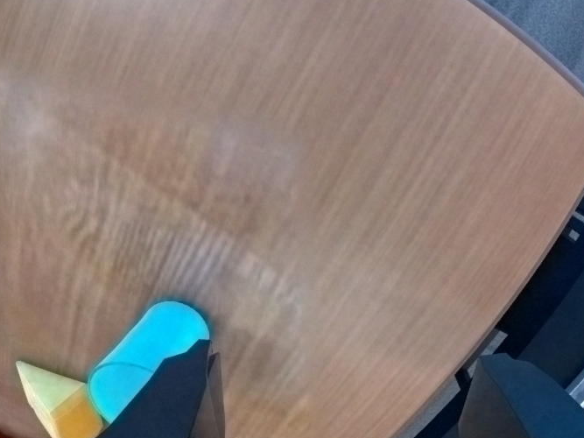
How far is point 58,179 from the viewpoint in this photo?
0.159 meters

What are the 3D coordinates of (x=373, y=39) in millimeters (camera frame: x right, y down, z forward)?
(29, -65, 135)

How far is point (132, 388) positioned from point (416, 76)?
17.1 centimetres

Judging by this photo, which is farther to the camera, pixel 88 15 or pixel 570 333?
pixel 570 333

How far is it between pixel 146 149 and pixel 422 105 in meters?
0.109

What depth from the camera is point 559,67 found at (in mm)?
133

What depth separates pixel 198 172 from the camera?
0.508 feet

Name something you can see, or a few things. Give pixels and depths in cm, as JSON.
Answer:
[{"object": "yellow cheese wedge", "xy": [73, 429], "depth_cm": 18.1}]

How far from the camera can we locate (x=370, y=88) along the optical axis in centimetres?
14.1

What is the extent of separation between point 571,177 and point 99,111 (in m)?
0.204

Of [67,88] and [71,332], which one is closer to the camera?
[67,88]

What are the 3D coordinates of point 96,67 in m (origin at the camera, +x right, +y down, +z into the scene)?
(-0.079, -0.061, 0.142)

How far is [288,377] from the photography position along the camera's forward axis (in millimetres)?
188

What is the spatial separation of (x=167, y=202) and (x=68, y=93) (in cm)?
6.5

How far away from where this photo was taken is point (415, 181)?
15.2 cm

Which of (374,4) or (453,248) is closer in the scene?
(374,4)

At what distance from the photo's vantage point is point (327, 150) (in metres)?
0.150

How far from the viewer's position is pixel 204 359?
7.1cm
